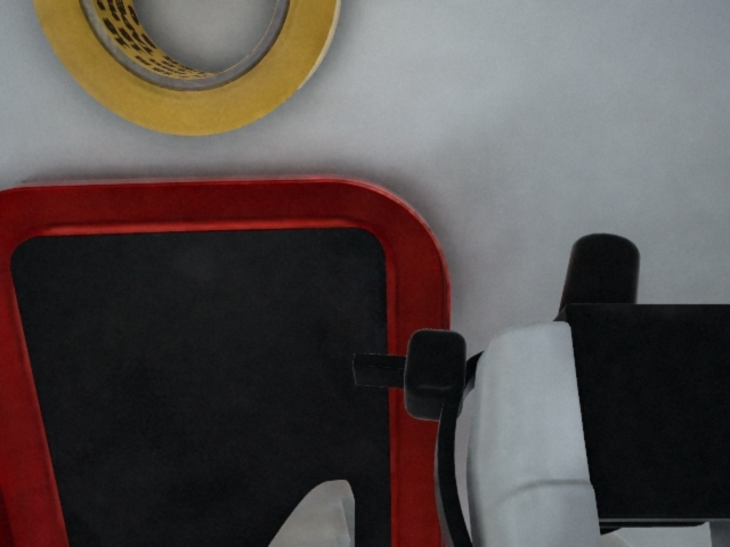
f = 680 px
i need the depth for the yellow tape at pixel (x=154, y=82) ~0.096 metres
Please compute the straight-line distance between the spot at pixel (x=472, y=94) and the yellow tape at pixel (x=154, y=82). ~0.052 metres
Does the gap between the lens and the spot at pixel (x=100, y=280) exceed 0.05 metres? yes
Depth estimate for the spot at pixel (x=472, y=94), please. ~0.115 metres
